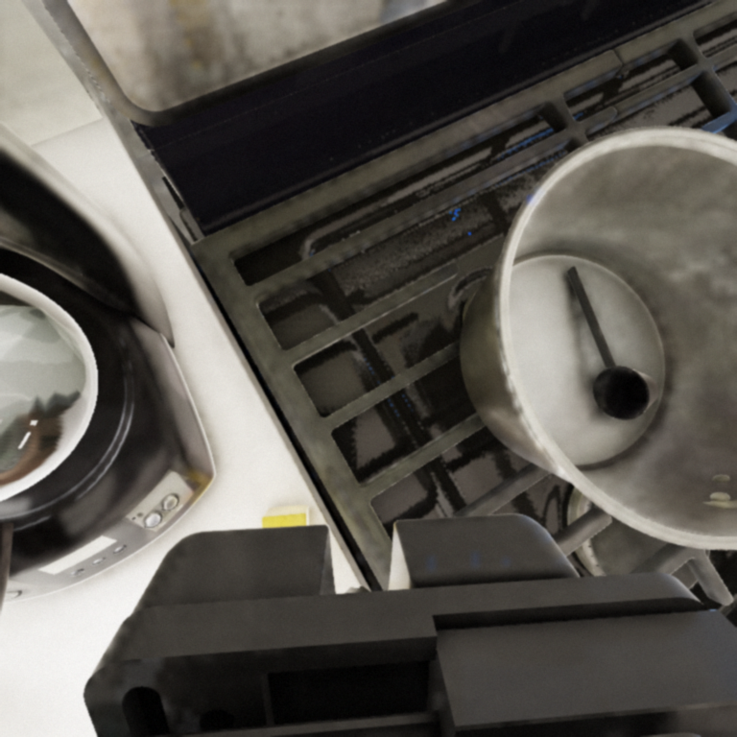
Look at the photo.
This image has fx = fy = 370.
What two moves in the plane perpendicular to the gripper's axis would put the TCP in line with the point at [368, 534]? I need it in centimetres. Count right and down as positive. [1.0, 4.3]
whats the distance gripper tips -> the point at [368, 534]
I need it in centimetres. 9.0
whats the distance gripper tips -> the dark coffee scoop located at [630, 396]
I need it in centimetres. 22.9
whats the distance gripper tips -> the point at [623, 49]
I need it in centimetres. 44.7
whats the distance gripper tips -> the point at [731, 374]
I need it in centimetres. 25.9
